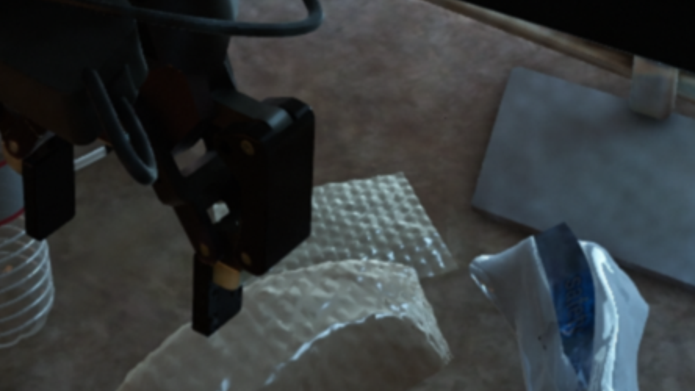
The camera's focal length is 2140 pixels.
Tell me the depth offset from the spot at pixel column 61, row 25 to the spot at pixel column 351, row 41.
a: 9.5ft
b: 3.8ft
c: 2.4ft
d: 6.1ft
c
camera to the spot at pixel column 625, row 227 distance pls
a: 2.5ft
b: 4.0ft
b
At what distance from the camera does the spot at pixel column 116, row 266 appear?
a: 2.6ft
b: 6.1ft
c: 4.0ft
c
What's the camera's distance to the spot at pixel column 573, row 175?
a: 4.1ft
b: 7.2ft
a
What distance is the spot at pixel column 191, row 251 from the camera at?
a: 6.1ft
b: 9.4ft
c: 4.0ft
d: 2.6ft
c
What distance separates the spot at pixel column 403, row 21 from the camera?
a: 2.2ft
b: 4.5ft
b
